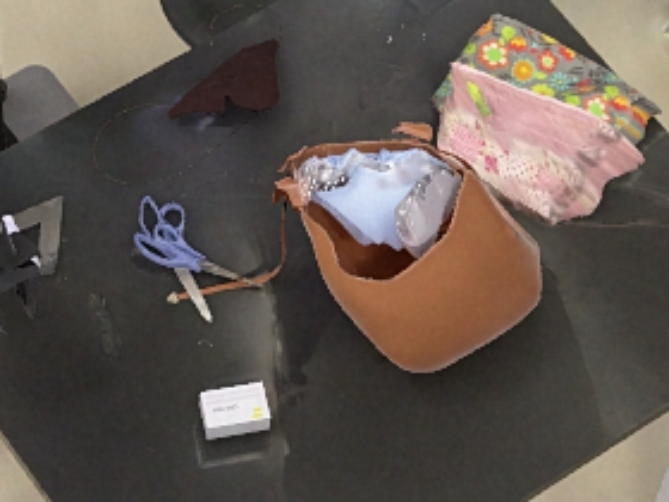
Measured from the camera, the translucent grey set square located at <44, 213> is 12.4 feet away.
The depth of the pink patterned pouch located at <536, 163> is 12.4 feet.
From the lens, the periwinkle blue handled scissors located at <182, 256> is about 12.2 feet away.
